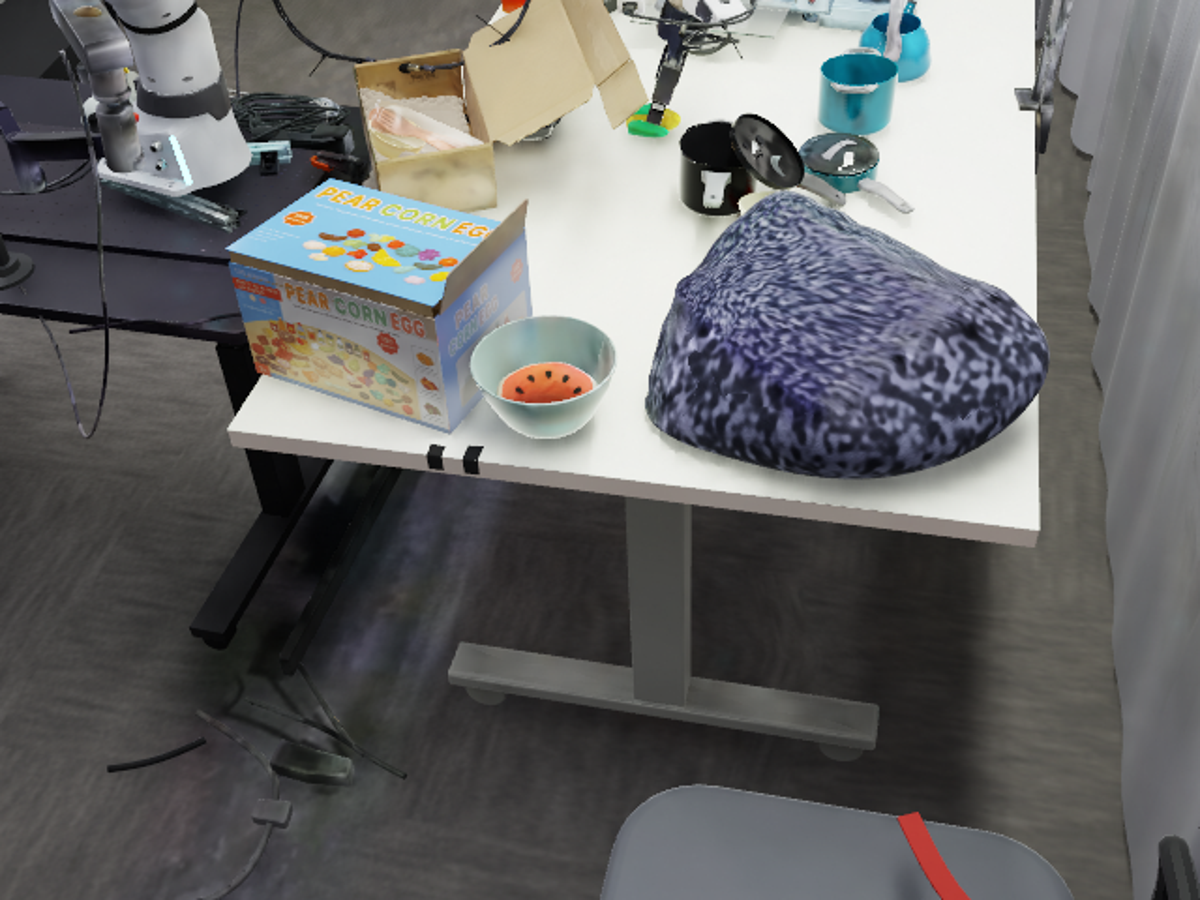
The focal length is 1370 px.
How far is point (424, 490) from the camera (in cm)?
262.9
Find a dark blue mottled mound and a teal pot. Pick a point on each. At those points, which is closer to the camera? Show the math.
Dark blue mottled mound: pixel (765, 317), depth ≈ 146.3 cm
Teal pot: pixel (865, 102), depth ≈ 198.6 cm
Depths: 146.3 < 198.6
Closer to the camera: dark blue mottled mound
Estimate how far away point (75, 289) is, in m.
1.906
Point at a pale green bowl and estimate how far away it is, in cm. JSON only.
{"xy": [593, 345], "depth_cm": 157.3}
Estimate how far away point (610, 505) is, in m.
2.577
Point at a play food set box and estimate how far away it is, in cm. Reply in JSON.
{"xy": [353, 280], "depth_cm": 149.2}
